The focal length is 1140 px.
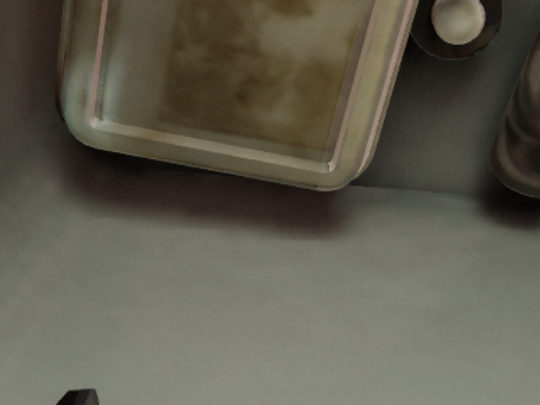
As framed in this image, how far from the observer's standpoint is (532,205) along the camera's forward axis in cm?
24.8

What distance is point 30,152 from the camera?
0.220 metres

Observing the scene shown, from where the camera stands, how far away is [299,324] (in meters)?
0.196

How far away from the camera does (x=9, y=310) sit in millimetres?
188

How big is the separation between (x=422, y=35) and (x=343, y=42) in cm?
2.7

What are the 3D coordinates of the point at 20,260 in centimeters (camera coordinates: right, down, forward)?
(-4.4, 1.0, 20.1)

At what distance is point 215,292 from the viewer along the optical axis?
20.3 cm

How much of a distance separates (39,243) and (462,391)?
0.081 m

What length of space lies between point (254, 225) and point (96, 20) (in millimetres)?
55

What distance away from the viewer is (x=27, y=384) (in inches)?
6.73

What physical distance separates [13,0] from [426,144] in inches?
3.66

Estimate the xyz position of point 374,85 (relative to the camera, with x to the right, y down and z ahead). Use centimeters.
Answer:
(1.9, -2.1, 20.4)

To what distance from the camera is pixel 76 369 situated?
176 mm

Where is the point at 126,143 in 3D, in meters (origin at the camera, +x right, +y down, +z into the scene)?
(-0.027, -0.011, 0.213)

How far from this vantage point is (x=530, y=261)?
0.228m

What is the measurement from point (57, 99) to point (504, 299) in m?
0.092

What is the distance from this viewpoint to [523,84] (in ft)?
0.747

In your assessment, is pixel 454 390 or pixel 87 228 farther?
pixel 87 228
